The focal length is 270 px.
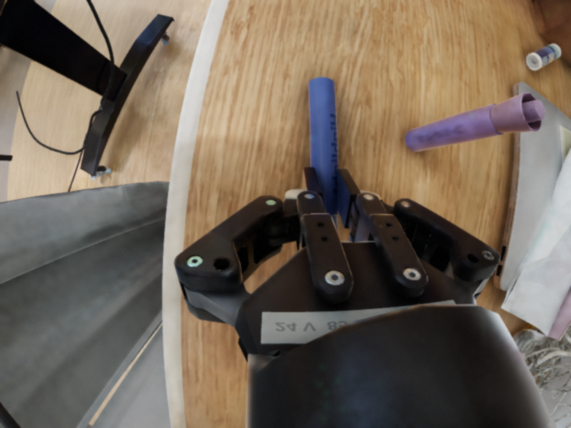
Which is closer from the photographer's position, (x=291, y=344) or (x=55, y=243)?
(x=291, y=344)

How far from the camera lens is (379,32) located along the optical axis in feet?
0.59

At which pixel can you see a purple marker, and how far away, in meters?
[462, 131], 0.123 meters

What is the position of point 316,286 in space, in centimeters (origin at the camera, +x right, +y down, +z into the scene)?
(0.9, 2.1, 7.5)

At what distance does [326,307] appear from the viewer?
0.242 feet

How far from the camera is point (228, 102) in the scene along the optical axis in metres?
0.18

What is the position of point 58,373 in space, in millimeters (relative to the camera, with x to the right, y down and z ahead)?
(-239, 168, 174)

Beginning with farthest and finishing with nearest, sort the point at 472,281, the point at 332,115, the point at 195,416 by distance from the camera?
the point at 195,416, the point at 332,115, the point at 472,281

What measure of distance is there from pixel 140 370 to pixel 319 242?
0.39 metres

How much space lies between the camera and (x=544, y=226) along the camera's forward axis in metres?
0.19

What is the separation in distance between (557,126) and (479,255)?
0.28 m

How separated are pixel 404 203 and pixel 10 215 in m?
0.29

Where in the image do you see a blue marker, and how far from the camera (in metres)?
(327,114), 0.161 metres

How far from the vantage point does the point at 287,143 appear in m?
0.19

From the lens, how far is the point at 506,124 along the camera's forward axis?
0.09 m

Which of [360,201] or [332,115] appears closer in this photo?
[360,201]

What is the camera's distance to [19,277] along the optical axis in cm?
15.5

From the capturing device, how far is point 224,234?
0.10 meters

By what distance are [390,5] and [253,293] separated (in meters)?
0.26
